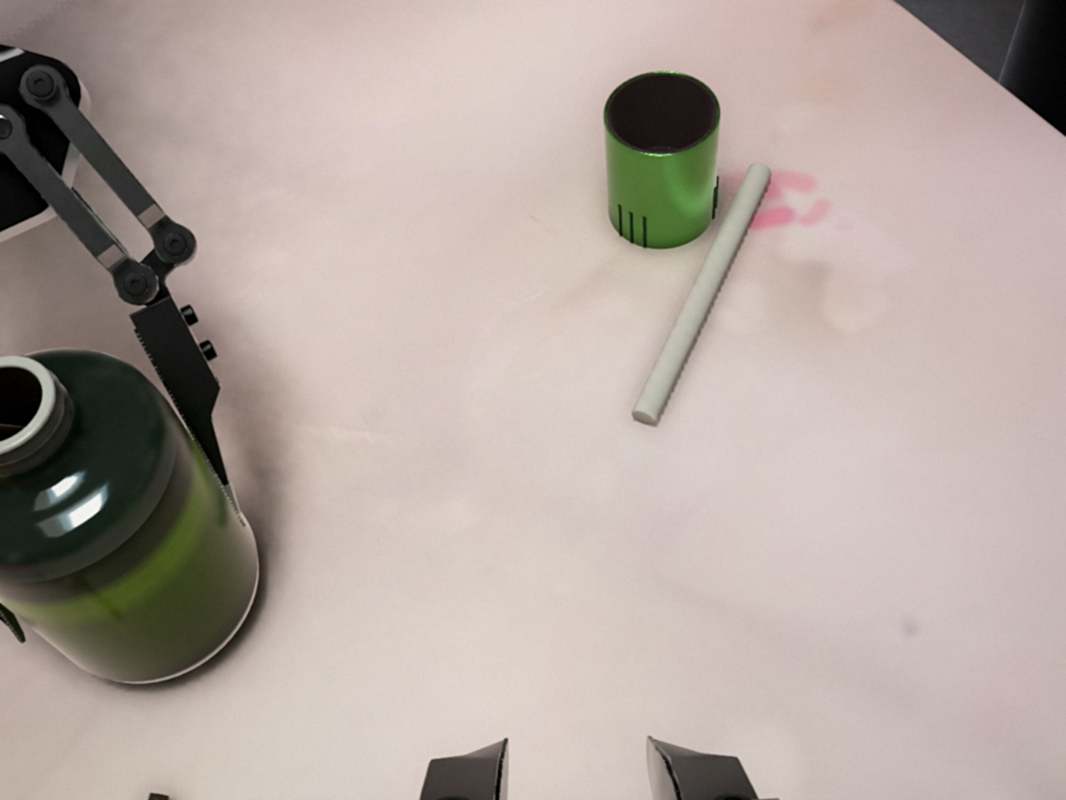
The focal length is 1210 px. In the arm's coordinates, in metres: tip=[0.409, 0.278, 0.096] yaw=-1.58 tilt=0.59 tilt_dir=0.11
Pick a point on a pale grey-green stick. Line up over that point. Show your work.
Pale grey-green stick: pixel (694, 316)
Spot straight below the gripper: below the image
Gap right in the image ≈ 0.036 m
Gap up in the image ≈ 0.154 m
Image right, in the arm's axes = (cos(yaw), sin(yaw)) = (cos(-1.58), sin(-1.58)) = (-0.009, -1.000)
Image up, in the arm's axes = (-sin(yaw), cos(yaw)) = (1.000, -0.009)
Move = gap right * image right + gap up * image up = 0.036 * (-0.009, -1.000) + 0.154 * (1.000, -0.009) = (0.154, -0.037) m
Target = tip + move = (0.409, 0.278) + (0.154, -0.037) = (0.563, 0.241) m
Distance to move = sqrt(0.154^2 + (-0.037)^2) = 0.158 m
Lined up to begin with (within 0.02 m)? 0.158 >= 0.02, so no
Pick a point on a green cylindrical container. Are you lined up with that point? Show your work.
Green cylindrical container: pixel (669, 207)
Spot straight below the gripper: below the image
Gap right in the image ≈ 0.029 m
Gap up in the image ≈ 0.186 m
Image right, in the arm's axes = (cos(yaw), sin(yaw)) = (cos(-1.58), sin(-1.58)) = (-0.009, -1.000)
Image up, in the arm's axes = (-sin(yaw), cos(yaw)) = (1.000, -0.009)
Move = gap right * image right + gap up * image up = 0.029 * (-0.009, -1.000) + 0.186 * (1.000, -0.009) = (0.186, -0.031) m
Target = tip + move = (0.409, 0.278) + (0.186, -0.031) = (0.595, 0.247) m
Distance to move = sqrt(0.186^2 + (-0.031)^2) = 0.189 m
Lined up (within 0.02 m)? 0.189 >= 0.02, so no
